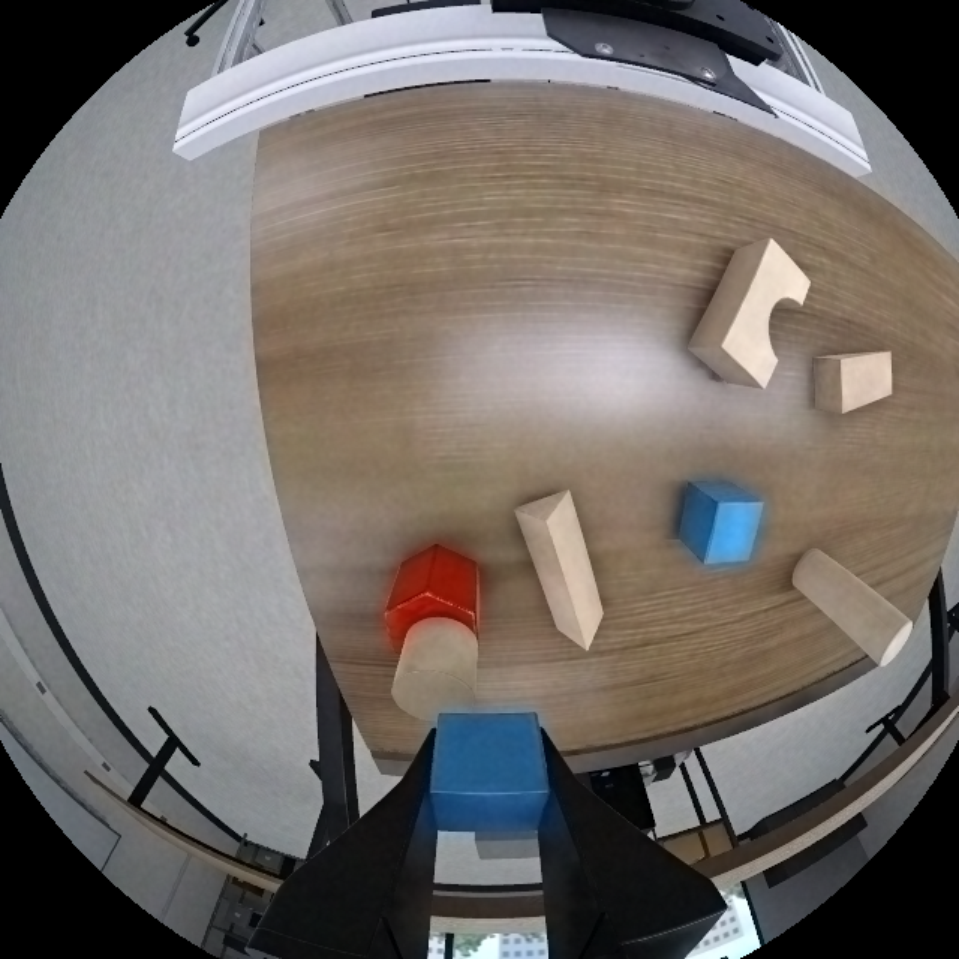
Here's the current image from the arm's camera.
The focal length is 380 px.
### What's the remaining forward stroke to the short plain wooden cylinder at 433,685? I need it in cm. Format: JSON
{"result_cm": 1.4}

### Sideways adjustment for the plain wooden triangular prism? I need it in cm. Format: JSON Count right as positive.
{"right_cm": 2.8}

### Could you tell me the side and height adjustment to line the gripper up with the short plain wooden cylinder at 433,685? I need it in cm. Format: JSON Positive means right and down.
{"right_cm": -1.9, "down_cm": -1.5}

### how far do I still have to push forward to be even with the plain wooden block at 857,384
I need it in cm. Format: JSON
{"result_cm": 1.9}

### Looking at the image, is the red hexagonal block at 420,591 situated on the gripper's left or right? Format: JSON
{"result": "left"}

